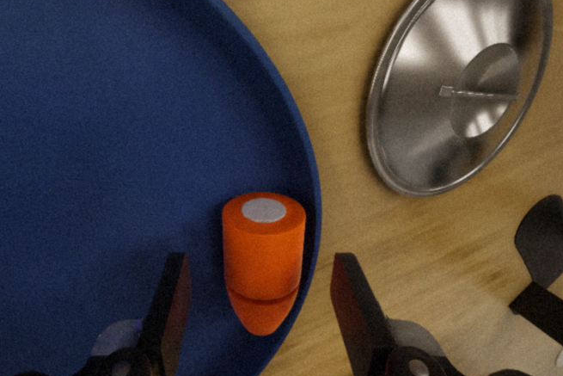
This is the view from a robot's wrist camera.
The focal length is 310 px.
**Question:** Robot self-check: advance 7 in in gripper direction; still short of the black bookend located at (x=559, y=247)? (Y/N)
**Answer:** N

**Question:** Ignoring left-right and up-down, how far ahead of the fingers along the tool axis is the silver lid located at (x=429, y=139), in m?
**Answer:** approximately 0.050 m

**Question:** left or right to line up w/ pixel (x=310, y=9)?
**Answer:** right

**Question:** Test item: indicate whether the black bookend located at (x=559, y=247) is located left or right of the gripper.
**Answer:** right

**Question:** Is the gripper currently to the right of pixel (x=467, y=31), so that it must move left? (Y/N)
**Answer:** N

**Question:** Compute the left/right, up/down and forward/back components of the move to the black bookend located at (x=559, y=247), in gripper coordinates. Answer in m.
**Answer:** 0.280 m right / 0.100 m down / 0.135 m forward

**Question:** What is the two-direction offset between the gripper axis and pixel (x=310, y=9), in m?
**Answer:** 0.019 m right / 0.089 m up

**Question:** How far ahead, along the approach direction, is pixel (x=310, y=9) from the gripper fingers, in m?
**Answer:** approximately 0.038 m

